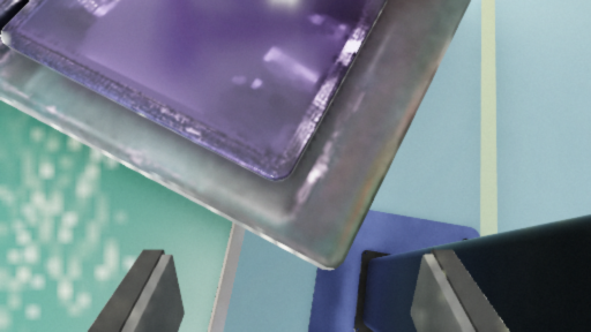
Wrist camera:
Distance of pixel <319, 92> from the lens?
about 15.1 centimeters

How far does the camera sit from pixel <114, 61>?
about 15.7 centimeters

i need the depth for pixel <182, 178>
about 14.7 centimeters

